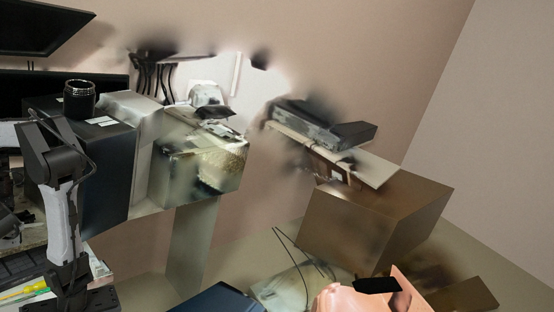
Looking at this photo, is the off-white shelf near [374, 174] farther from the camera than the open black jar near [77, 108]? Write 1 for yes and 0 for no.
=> 1
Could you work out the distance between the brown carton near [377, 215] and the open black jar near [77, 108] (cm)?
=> Around 180 centimeters.
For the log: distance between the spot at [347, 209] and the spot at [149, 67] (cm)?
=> Around 144 centimeters.
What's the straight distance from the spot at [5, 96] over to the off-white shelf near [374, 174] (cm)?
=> Around 187 centimeters.
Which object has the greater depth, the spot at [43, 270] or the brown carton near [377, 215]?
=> The brown carton near [377, 215].
